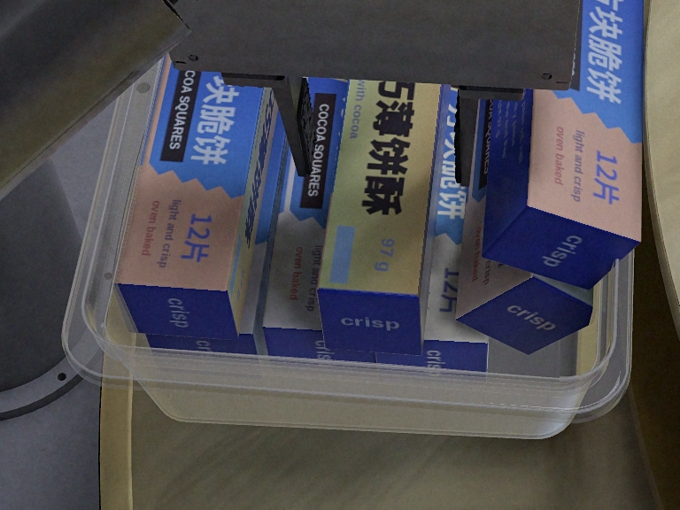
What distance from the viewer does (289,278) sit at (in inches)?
31.08

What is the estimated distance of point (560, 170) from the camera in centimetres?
69.1

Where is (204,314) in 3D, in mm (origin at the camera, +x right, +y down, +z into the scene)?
(-64, 28, 753)

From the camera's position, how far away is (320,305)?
732 mm

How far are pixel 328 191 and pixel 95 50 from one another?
1.260 feet

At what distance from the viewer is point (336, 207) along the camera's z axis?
744 mm

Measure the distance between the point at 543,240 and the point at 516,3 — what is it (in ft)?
0.430

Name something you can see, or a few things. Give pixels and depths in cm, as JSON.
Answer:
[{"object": "clear plastic bin", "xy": [105, 327], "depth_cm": 72.0}]

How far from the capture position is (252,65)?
658 mm

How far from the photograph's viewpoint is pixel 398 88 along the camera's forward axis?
77.9 centimetres

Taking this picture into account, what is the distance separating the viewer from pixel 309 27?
62.9cm

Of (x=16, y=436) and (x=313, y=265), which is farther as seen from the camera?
(x=16, y=436)

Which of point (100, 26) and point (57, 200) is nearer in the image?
point (100, 26)

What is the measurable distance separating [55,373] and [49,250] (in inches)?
4.83

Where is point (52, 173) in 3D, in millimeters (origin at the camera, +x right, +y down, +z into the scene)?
(-194, -55, 1078)

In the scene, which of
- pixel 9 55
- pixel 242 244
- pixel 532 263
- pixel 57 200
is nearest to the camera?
pixel 9 55

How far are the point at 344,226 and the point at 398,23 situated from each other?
0.142 meters

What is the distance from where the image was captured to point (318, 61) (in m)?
0.650
